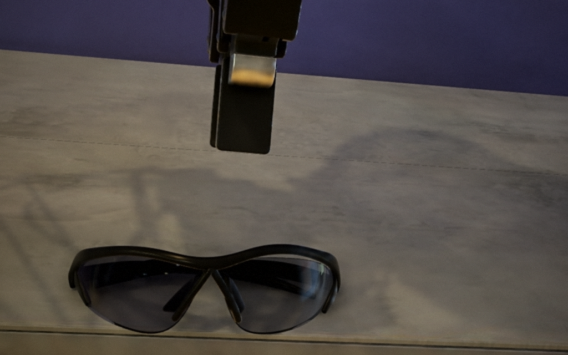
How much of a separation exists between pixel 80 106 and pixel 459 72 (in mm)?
411

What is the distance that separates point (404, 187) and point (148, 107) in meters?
0.231

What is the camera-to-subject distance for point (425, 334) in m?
0.362

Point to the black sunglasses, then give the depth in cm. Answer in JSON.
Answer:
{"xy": [278, 295], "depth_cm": 34.2}

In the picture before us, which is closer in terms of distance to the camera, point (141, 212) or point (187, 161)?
point (141, 212)

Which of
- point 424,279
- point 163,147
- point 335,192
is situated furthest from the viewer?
point 163,147

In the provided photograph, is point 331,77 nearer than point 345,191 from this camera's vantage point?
No

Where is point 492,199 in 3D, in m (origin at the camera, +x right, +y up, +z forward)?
(0.149, -0.016, 0.520)

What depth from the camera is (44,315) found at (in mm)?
342

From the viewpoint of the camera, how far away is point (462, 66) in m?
0.791

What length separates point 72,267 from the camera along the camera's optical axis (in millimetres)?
360

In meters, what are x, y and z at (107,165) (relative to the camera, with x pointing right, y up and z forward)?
(-0.122, 0.009, 0.502)

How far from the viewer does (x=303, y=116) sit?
638 millimetres

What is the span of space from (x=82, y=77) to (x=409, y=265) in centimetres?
38.6

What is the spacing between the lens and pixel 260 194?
48.6cm

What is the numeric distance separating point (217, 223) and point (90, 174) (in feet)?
0.337

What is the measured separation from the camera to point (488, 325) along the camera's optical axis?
1.232 feet

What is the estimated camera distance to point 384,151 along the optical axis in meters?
0.583
